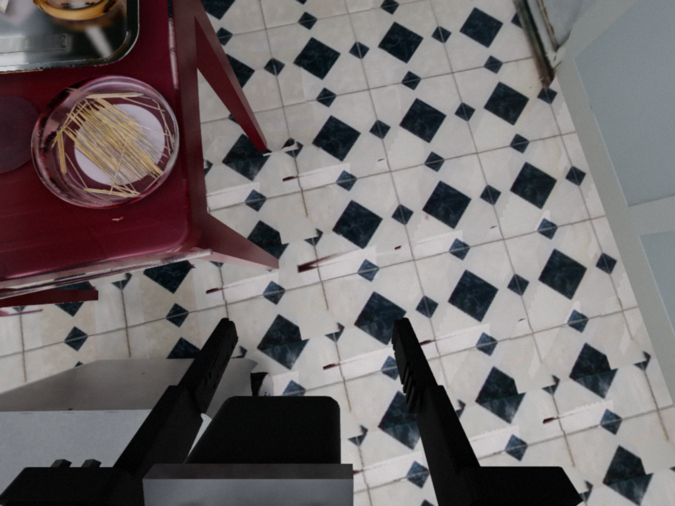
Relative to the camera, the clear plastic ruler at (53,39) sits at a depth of 11.1 inches.
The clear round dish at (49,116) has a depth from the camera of 10.5 inches.
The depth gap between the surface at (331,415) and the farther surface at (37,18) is 9.6 inches.
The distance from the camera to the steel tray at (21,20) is 11.3 inches.
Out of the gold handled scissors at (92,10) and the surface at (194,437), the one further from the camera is the gold handled scissors at (92,10).
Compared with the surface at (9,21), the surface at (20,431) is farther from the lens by 4.3 inches.
